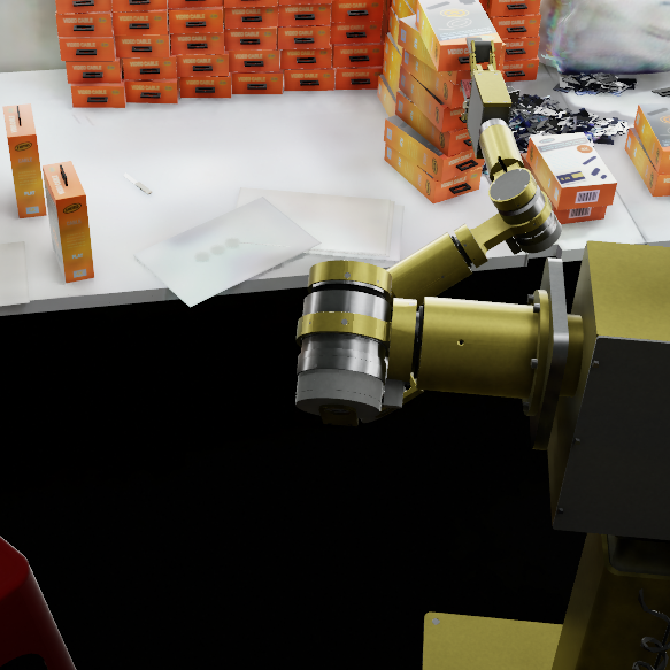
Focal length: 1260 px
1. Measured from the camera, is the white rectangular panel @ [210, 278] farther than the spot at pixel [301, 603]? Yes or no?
No
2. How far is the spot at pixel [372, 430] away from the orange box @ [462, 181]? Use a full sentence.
In the real scene, the spot at pixel [372, 430] and the orange box @ [462, 181] are separated by 0.79 metres, point to point.
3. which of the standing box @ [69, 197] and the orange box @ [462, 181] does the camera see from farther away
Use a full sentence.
Of the standing box @ [69, 197] and the orange box @ [462, 181], the camera is farther from the orange box.
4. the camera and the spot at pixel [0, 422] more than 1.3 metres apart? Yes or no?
Yes
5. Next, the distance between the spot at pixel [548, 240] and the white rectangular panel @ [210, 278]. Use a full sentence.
Measured in 3D, the distance from the spot at pixel [548, 240] to the white rectangular panel @ [210, 278] is 0.57 metres.
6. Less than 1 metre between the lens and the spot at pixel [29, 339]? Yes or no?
No
